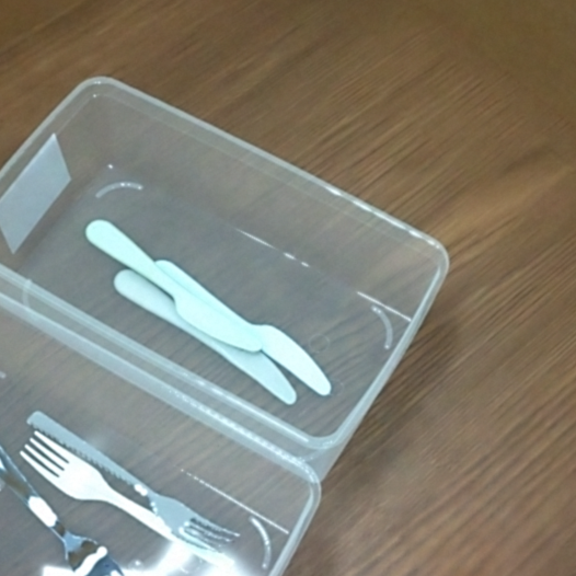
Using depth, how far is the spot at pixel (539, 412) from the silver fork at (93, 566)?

34.3 cm

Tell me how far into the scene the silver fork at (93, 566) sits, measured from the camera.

It's roughly 79.2 cm from the lens.

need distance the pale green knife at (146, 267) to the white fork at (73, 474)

My estimate is 17.0 cm.

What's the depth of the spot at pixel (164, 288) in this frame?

The spot at pixel (164, 288) sits about 90.4 cm away.

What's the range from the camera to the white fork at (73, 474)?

Its depth is about 83.9 cm.

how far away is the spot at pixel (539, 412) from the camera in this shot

Looks like 88.1 cm.

